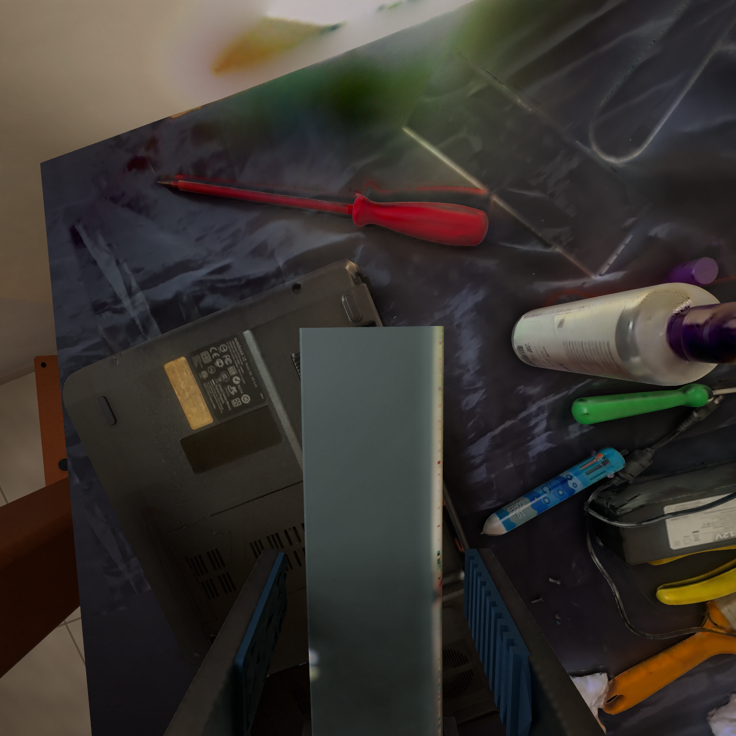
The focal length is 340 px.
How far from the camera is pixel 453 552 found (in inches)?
10.76

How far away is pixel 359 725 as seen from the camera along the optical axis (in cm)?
11.4

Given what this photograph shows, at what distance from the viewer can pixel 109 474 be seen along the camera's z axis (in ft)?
0.85

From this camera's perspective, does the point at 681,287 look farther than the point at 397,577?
Yes

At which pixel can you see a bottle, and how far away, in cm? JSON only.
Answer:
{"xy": [646, 314], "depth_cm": 14.9}

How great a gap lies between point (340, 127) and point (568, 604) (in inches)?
17.67

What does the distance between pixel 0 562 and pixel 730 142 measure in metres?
0.81

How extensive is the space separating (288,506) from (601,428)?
0.27 m

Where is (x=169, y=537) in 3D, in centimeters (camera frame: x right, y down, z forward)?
(-15.1, 12.9, 25.7)

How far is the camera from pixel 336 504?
10.7 centimetres

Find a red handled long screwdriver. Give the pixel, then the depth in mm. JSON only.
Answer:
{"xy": [448, 222], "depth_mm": 248}

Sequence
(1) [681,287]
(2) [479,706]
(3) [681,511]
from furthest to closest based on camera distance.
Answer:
(2) [479,706], (3) [681,511], (1) [681,287]

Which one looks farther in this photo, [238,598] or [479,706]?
[479,706]

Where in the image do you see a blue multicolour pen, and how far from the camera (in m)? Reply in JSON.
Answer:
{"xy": [579, 472], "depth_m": 0.276}

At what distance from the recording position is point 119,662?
1.004ft

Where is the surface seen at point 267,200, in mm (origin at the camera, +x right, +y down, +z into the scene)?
(-79, -131, 265)

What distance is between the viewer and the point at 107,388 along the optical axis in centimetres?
24.8

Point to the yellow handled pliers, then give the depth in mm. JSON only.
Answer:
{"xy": [674, 597], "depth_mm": 288}

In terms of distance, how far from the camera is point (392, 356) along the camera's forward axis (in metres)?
0.10

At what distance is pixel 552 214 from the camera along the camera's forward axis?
10.81 inches

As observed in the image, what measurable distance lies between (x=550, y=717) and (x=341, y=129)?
0.34 meters

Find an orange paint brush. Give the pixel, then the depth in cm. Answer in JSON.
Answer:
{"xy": [639, 675], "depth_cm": 29.6}
